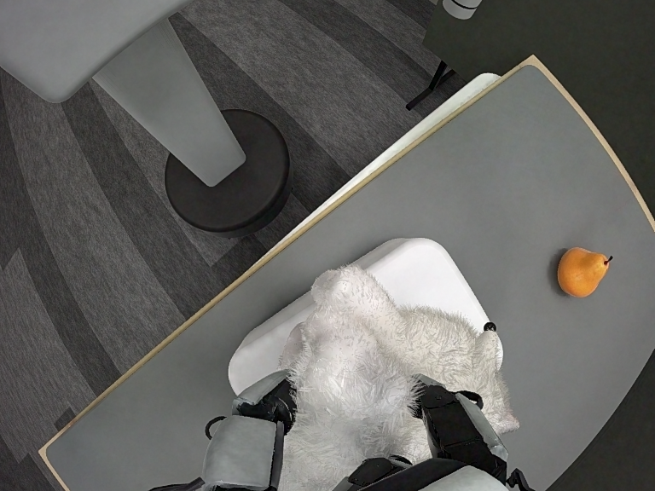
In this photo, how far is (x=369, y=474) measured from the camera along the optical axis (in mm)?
125

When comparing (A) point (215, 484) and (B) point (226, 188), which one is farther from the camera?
(B) point (226, 188)

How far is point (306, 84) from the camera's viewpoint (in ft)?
4.255

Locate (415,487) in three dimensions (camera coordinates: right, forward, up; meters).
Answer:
(0.026, 0.075, -0.070)

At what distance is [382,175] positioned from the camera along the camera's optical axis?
1.406 feet

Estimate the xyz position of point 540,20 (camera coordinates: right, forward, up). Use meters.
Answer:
(0.581, 0.616, 0.616)

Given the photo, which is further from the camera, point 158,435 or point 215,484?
point 158,435

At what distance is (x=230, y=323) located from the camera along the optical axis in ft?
1.319

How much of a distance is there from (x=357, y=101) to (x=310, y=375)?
1.323 metres

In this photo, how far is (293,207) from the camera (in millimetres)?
1225

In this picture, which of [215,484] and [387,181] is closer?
[215,484]

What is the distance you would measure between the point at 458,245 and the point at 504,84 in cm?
30.0

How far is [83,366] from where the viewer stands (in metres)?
1.130

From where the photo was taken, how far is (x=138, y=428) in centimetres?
37.9

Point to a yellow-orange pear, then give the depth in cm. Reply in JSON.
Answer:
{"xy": [578, 271], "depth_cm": 35.6}

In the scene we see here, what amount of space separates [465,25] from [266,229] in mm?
1018

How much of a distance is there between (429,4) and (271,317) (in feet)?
5.920

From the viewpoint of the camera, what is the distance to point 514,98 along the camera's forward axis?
44.9 centimetres
